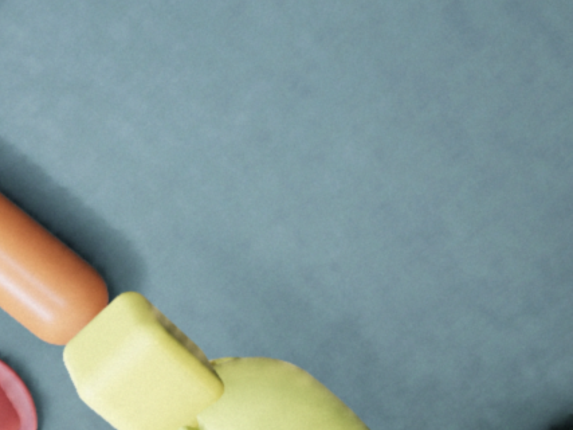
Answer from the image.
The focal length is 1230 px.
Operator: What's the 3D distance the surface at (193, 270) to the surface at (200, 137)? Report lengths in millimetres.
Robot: 31 mm
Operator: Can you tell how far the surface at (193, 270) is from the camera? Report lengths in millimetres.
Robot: 278 mm
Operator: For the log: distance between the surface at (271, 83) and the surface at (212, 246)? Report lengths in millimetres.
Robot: 40 mm
